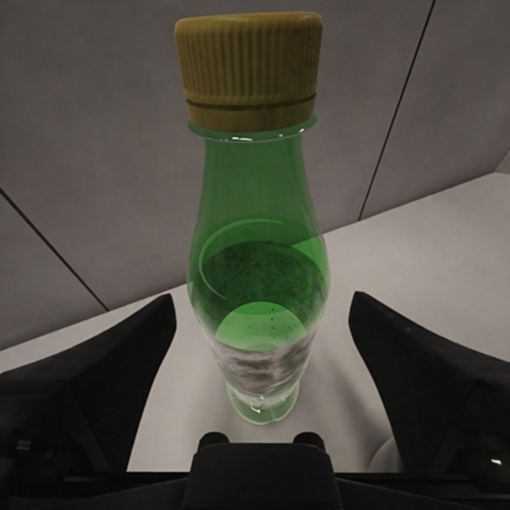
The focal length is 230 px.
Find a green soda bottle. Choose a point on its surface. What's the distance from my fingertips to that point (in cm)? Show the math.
Where the fingertips would meet: pixel (261, 307), depth ≈ 12.6 cm
Green soda bottle: pixel (233, 251), depth ≈ 6.5 cm
Forward = object depth - fingertip depth = 6.5 - 12.6 = -6.1 cm
Right of the fingertips ≈ -1.0 cm
Down from the fingertips ≈ -2.9 cm
Total distance = √(forward² + right² + down²) = √((-6.1)² + (-1.0)² + (-2.9)²) = 6.8 cm
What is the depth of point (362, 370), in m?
0.227
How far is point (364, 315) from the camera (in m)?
0.106
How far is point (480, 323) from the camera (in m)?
0.257
